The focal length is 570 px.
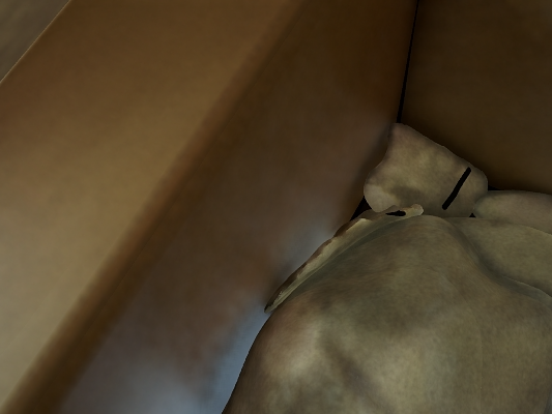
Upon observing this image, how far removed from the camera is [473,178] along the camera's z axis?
446mm

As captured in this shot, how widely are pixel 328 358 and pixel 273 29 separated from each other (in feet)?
0.50

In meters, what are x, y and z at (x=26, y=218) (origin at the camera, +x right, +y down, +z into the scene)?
(-0.092, 0.004, 0.208)

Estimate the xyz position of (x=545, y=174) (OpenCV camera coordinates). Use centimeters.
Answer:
(19.9, -2.4, 42.4)

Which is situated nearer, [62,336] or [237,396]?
[62,336]

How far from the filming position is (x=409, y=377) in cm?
27.7

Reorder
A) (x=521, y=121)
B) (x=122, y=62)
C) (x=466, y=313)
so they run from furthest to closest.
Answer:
(x=521, y=121), (x=466, y=313), (x=122, y=62)

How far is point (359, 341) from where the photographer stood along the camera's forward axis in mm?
279

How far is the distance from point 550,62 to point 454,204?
0.13 metres

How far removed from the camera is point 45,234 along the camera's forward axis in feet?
0.67

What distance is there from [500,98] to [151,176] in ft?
0.88

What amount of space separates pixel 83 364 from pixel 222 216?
0.264 feet

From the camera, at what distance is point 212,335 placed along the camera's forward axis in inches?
11.39

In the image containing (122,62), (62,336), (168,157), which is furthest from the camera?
(122,62)

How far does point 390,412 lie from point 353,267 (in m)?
0.09

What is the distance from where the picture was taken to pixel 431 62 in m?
0.39

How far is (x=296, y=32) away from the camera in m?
0.23

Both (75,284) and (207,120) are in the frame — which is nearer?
(75,284)

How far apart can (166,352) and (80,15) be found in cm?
15.2

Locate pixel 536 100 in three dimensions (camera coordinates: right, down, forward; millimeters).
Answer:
(166, -68, 364)

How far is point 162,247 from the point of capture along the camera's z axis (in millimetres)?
208

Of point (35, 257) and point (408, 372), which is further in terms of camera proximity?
point (408, 372)

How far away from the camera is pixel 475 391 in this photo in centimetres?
28.9
